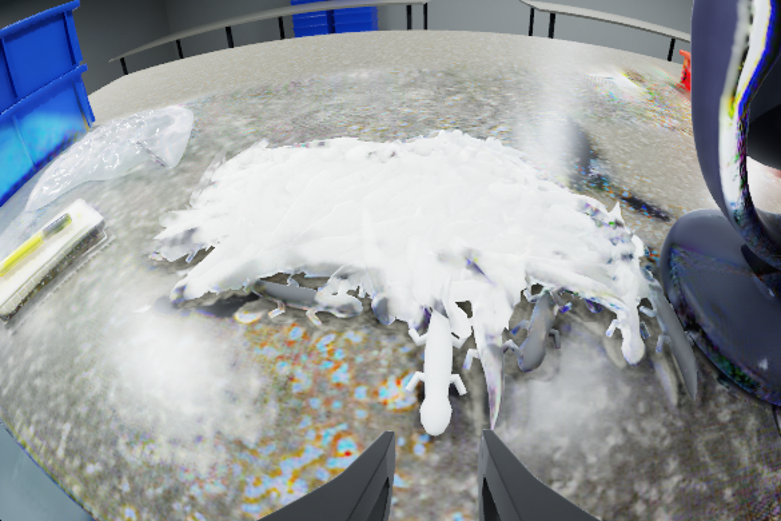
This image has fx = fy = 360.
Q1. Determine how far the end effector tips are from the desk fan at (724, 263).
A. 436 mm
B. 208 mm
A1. B

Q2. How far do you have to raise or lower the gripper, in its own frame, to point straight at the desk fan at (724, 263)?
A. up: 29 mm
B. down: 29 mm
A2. A

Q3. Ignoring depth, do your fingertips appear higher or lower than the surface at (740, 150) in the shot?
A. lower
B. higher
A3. A

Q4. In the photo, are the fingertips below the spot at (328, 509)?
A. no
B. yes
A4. A

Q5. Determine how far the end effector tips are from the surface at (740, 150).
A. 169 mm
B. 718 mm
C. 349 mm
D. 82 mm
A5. A

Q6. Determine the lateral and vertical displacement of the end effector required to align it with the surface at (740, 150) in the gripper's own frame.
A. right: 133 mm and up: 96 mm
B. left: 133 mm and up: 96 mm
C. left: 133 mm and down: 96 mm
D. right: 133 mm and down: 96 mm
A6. A

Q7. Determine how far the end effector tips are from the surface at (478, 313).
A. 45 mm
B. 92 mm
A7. B

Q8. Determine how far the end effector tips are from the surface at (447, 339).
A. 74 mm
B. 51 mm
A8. A

